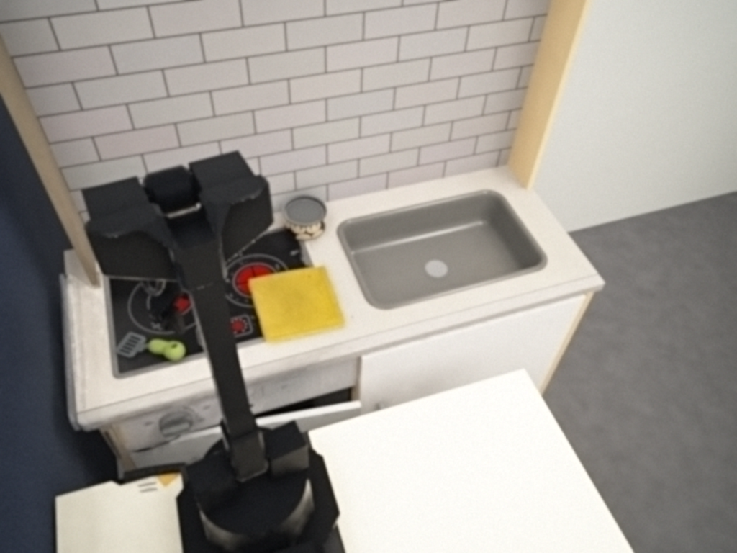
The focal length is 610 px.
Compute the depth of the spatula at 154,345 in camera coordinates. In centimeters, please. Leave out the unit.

76.7

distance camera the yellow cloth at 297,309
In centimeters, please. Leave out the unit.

82.5

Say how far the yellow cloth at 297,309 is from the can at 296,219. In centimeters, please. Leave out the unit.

15.0

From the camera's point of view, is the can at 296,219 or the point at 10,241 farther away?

can at 296,219

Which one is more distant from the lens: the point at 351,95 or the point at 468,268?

point at 468,268

